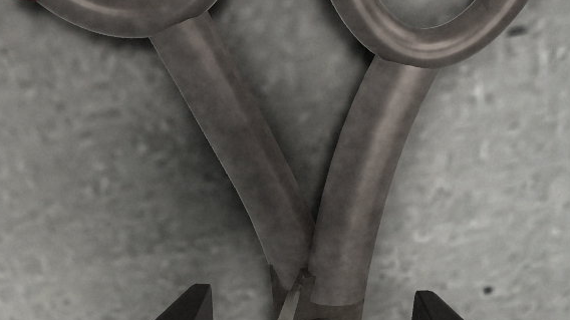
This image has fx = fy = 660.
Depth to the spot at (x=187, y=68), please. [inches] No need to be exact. 4
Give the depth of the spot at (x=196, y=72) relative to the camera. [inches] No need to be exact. 4
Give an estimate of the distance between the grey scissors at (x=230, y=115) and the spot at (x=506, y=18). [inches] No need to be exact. 2
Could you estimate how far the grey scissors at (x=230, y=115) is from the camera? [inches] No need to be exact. 4
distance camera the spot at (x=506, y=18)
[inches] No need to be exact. 4
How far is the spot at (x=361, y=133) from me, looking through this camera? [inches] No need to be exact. 4
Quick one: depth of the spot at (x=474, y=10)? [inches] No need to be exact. 4
